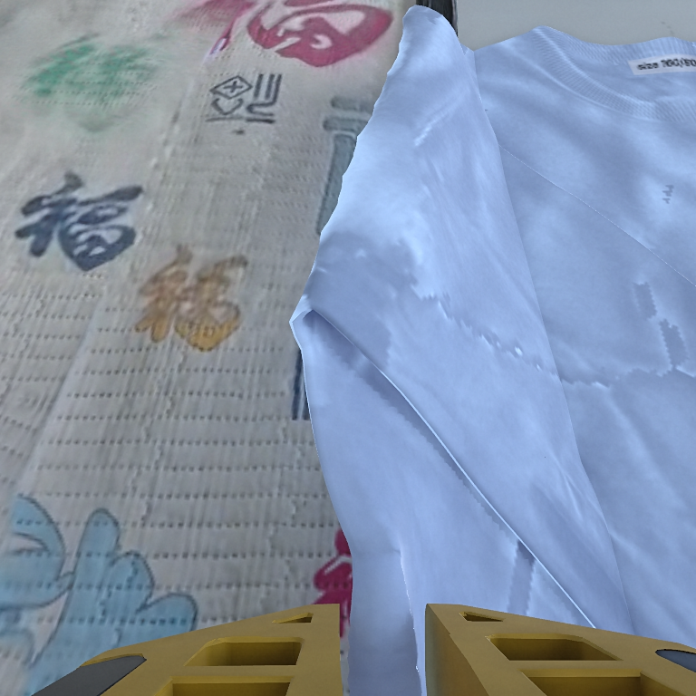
| the surface at [635, 527] depth estimate | 184 mm |
| the surface at [475, 604] depth value | 127 mm |
| the surface at [388, 288] camera range | 143 mm |
| closest to lens, the surface at [479, 214] or the surface at [521, 590] | the surface at [521, 590] |
